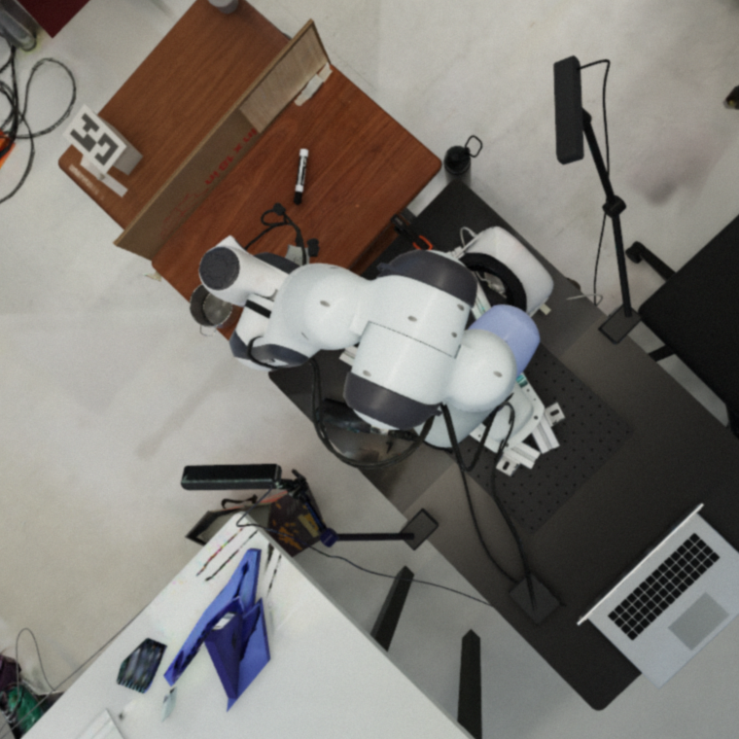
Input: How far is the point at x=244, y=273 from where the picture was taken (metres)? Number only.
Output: 1.15
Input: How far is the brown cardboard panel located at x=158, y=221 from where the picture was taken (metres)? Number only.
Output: 1.59
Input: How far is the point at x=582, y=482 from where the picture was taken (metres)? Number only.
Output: 1.54
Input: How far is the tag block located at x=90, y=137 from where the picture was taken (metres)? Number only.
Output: 1.71
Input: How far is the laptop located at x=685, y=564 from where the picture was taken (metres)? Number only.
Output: 1.50
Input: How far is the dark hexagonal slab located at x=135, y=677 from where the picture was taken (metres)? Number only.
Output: 1.58
